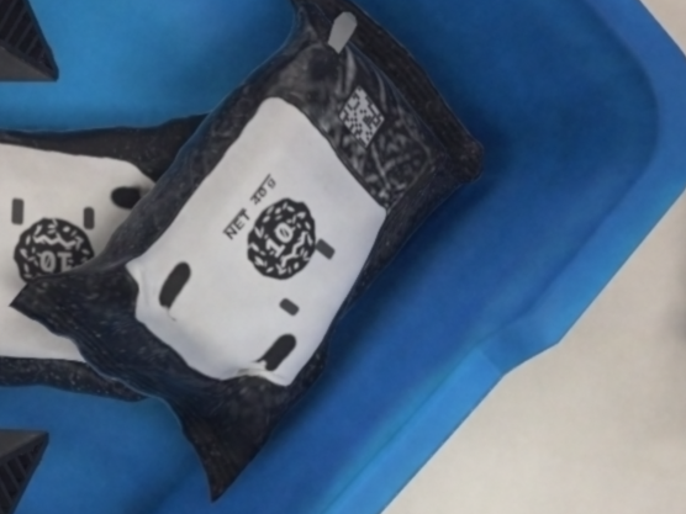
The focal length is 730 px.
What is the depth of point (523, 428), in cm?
25.3
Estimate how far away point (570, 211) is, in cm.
18.5
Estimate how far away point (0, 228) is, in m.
0.20
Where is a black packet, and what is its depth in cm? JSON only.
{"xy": [269, 218], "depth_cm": 18.8}
